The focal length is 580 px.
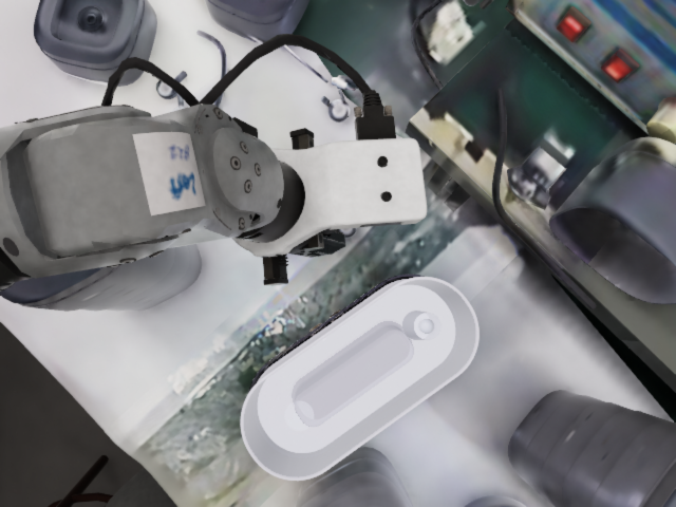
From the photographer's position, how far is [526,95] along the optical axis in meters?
0.379

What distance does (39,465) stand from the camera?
3.892ft

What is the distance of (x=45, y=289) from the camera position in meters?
0.306

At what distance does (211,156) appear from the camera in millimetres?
252

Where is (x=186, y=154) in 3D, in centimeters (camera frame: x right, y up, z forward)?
(-5.8, 3.8, 22.3)

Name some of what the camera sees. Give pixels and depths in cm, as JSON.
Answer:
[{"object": "dark grey container", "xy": [584, 467], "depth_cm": 33.2}, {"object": "white oval tank", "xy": [357, 390], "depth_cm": 38.1}]

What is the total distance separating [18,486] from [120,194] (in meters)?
1.235

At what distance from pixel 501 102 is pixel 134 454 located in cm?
37.8

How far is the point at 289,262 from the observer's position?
1.572 feet

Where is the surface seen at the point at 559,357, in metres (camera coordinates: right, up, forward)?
(0.178, -0.084, 0.471)

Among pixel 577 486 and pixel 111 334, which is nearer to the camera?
pixel 577 486

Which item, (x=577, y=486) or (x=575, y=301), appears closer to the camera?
(x=577, y=486)

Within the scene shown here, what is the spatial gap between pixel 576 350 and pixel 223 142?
1.142 ft

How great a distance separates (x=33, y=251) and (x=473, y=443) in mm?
367

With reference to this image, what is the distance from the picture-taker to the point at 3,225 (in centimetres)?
20.2

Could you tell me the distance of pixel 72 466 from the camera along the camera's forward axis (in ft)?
3.891

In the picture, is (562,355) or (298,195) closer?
(298,195)

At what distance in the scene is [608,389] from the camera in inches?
18.44
